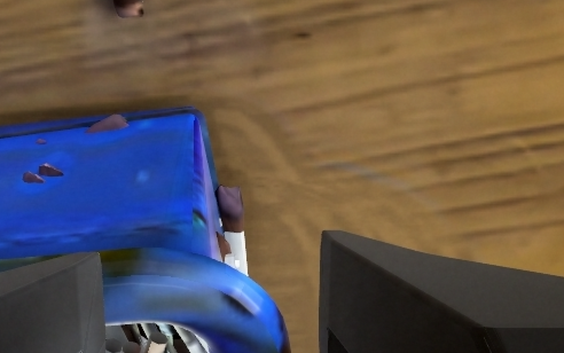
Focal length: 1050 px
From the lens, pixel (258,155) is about 22.6 cm away.
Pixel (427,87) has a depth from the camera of 21.5 cm.
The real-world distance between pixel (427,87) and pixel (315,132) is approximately 2.5 cm.
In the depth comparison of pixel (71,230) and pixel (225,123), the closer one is pixel (71,230).
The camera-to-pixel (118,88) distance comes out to 21.6 cm.
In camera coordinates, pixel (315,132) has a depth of 22.2 cm.
